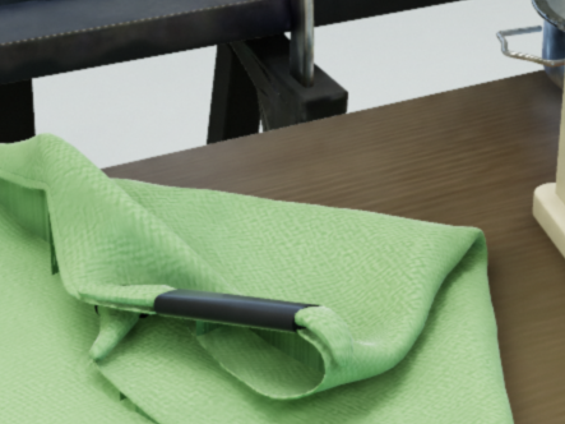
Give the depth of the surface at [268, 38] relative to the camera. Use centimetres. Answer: around 83.3 cm
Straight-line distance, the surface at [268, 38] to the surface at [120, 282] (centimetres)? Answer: around 30.1 cm
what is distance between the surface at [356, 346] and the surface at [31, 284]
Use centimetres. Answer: around 12.1 cm
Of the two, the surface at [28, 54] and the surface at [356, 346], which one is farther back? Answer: the surface at [28, 54]
